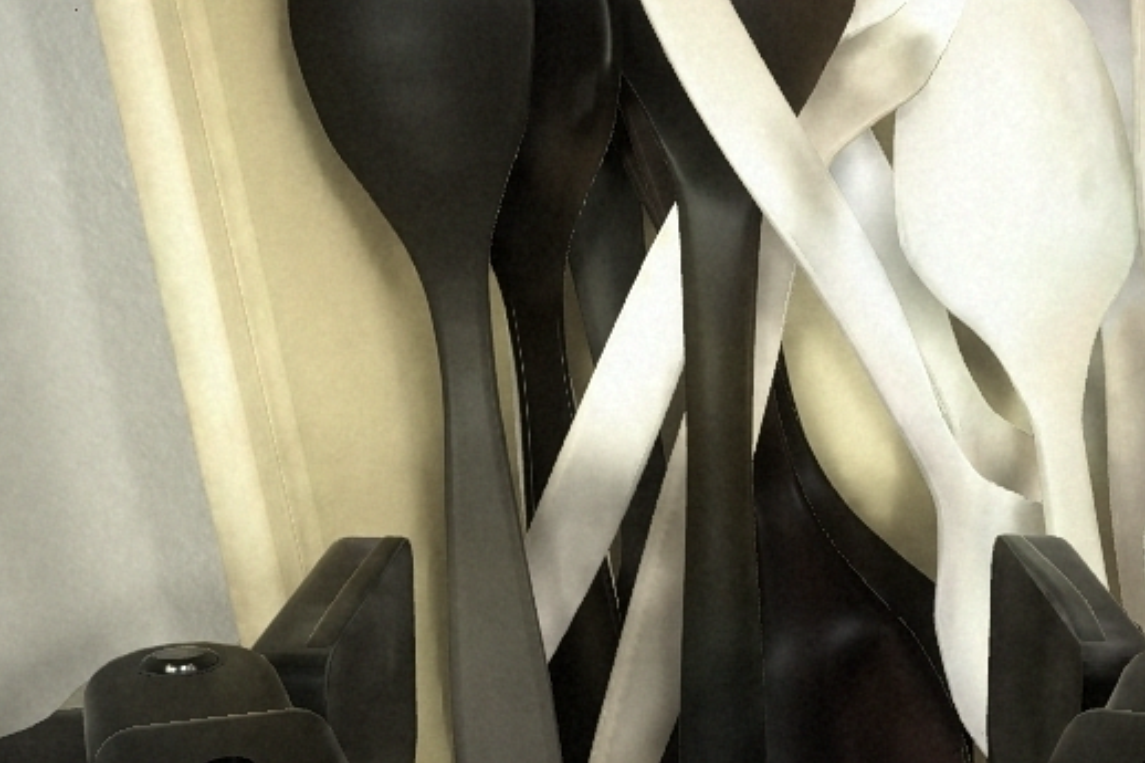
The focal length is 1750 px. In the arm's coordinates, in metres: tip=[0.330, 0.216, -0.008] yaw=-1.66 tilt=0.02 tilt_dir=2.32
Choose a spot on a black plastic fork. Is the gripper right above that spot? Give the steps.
Black plastic fork: pixel (460, 98)
Going straight down, the gripper lands at: (703, 497)
Gap right in the image ≈ -0.028 m
Gap up in the image ≈ 0.049 m
Image right, in the arm's axes = (cos(yaw), sin(yaw)) = (cos(-1.66), sin(-1.66)) = (-0.089, -0.996)
Image up, in the arm's axes = (-sin(yaw), cos(yaw)) = (0.996, -0.089)
Move = gap right × image right + gap up × image up = -0.028 × (-0.089, -0.996) + 0.049 × (0.996, -0.089) = (0.051, 0.024) m
Goal = tip + move = (0.330, 0.216) + (0.051, 0.024) = (0.381, 0.240) m
Length of the move = √(0.051² + 0.024²) = 0.056 m
Lined up (within 0.02 m)? 0.056 ≥ 0.02, so no
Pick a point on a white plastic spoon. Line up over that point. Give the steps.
White plastic spoon: pixel (995, 107)
Going straight down, the gripper lands at: (703, 497)
Gap right in the image ≈ 0.036 m
Gap up in the image ≈ 0.047 m
Image right, in the arm's axes = (cos(yaw), sin(yaw)) = (cos(-1.66), sin(-1.66)) = (-0.089, -0.996)
Image up, in the arm's axes = (-sin(yaw), cos(yaw)) = (0.996, -0.089)
Move = gap right × image right + gap up × image up = 0.036 × (-0.089, -0.996) + 0.047 × (0.996, -0.089) = (0.044, -0.040) m
Goal = tip + move = (0.330, 0.216) + (0.044, -0.040) = (0.374, 0.176) m
Length of the move = √(0.044² + (-0.040)²) = 0.059 m
Lined up before moving (within 0.02 m)? 0.059 ≥ 0.02, so no
